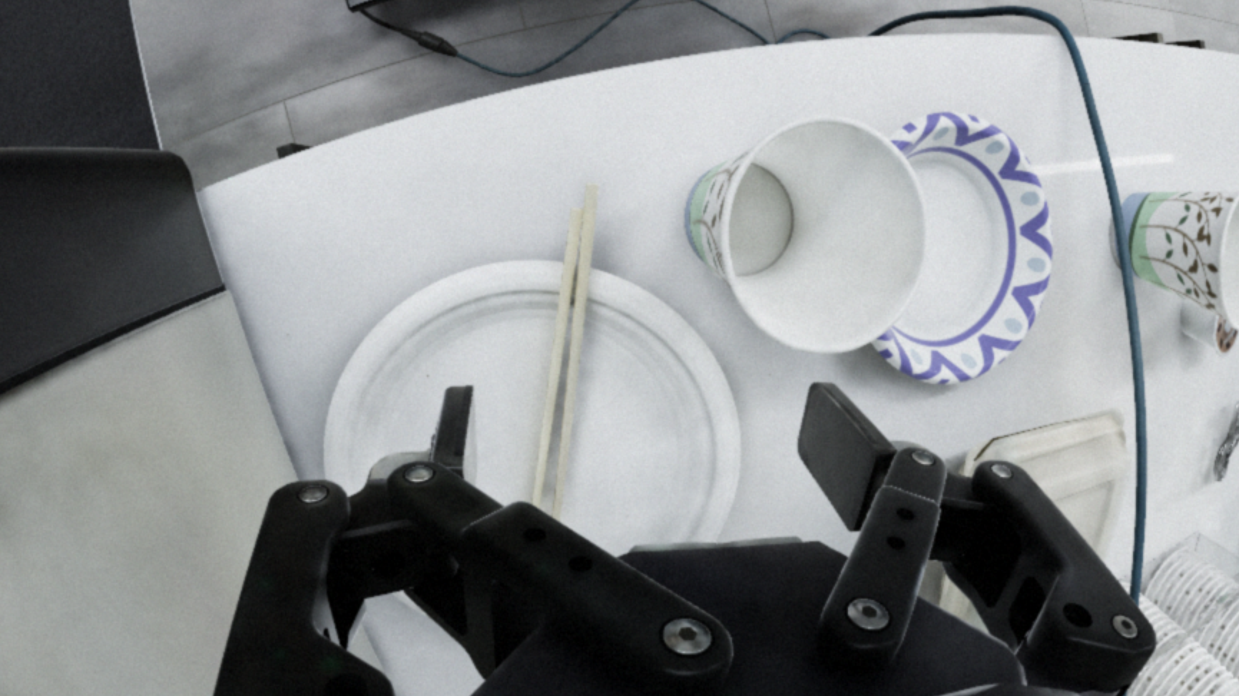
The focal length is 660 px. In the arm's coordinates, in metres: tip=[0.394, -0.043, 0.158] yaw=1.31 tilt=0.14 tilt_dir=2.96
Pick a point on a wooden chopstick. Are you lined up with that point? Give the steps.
Wooden chopstick: at (550, 398)
Spot straight below the gripper: (581, 302)
Error right in the image ≈ -0.014 m
Error up in the image ≈ -0.051 m
Image right, in the arm's axes = (cos(yaw), sin(yaw)) = (cos(1.31), sin(1.31)) = (0.258, 0.966)
Image up, in the arm's axes = (-sin(yaw), cos(yaw)) = (-0.966, 0.258)
Move = error right · image right + error up · image up = -0.014 · (0.258, 0.966) + (-0.051) · (-0.966, 0.258) = (0.046, -0.027) m
Target = tip + move = (0.394, -0.043) + (0.046, -0.027) = (0.440, -0.070) m
Distance to move = √(0.046² + (-0.027)²) = 0.053 m
Lined up (within 0.02 m)? 0.053 ≥ 0.02, so no
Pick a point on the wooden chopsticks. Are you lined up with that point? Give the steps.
Wooden chopsticks: at (566, 434)
Spot straight below the gripper: (581, 302)
Error right in the image ≈ -0.006 m
Error up in the image ≈ -0.072 m
Image right, in the arm's axes = (cos(yaw), sin(yaw)) = (cos(1.31), sin(1.31)) = (0.258, 0.966)
Image up, in the arm's axes = (-sin(yaw), cos(yaw)) = (-0.966, 0.258)
Move = error right · image right + error up · image up = -0.006 · (0.258, 0.966) + (-0.072) · (-0.966, 0.258) = (0.068, -0.024) m
Target = tip + move = (0.394, -0.043) + (0.068, -0.024) = (0.462, -0.067) m
Distance to move = √(0.068² + (-0.024)²) = 0.072 m
Lined up (within 0.02 m)? 0.072 ≥ 0.02, so no
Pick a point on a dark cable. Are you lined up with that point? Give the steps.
Dark cable: at (1143, 456)
Spot straight below the gripper: (581, 302)
Error right in the image ≈ 0.326 m
Error up in the image ≈ -0.058 m
Image right, in the arm's axes = (cos(yaw), sin(yaw)) = (cos(1.31), sin(1.31)) = (0.258, 0.966)
Image up, in the arm's axes = (-sin(yaw), cos(yaw)) = (-0.966, 0.258)
Move = error right · image right + error up · image up = 0.326 · (0.258, 0.966) + (-0.058) · (-0.966, 0.258) = (0.140, 0.300) m
Target = tip + move = (0.394, -0.043) + (0.140, 0.300) = (0.534, 0.257) m
Distance to move = √(0.140² + 0.300²) = 0.331 m
Lined up (within 0.02 m)? 0.331 ≥ 0.02, so no
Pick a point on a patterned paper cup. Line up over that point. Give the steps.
Patterned paper cup: at (778, 221)
Spot straight below the gripper: (581, 302)
Error right in the image ≈ 0.106 m
Error up in the image ≈ 0.042 m
Image right, in the arm's axes = (cos(yaw), sin(yaw)) = (cos(1.31), sin(1.31)) = (0.258, 0.966)
Image up, in the arm's axes = (-sin(yaw), cos(yaw)) = (-0.966, 0.258)
Move = error right · image right + error up · image up = 0.106 · (0.258, 0.966) + 0.042 · (-0.966, 0.258) = (-0.013, 0.113) m
Target = tip + move = (0.394, -0.043) + (-0.013, 0.113) = (0.381, 0.070) m
Distance to move = √((-0.013)² + 0.113²) = 0.114 m
Lined up to begin with (within 0.02 m)? 0.114 ≥ 0.02, so no
